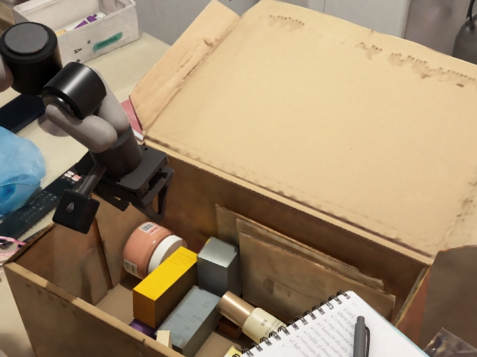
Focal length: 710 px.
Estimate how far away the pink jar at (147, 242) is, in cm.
114.1
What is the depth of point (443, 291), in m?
1.160
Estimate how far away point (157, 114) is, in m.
1.099
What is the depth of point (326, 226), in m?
0.955
